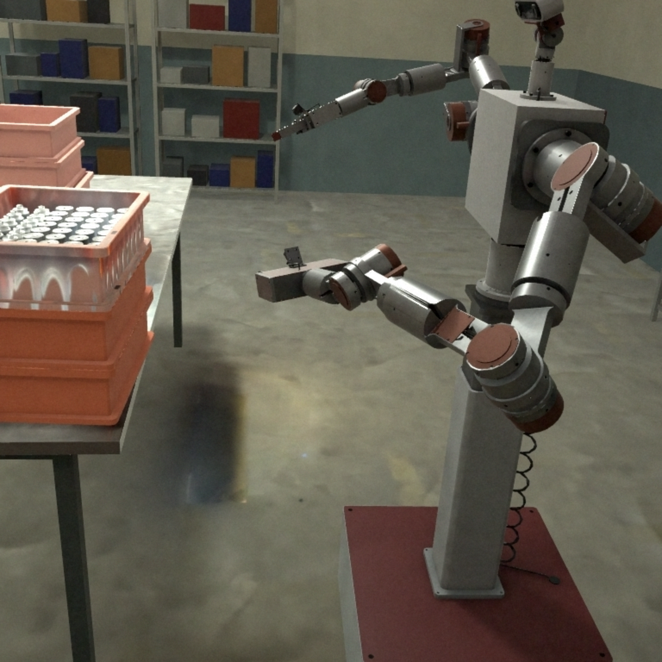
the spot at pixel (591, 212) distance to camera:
114 cm
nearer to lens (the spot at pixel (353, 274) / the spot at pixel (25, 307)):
the spot at pixel (353, 274)
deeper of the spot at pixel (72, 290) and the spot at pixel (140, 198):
the spot at pixel (140, 198)
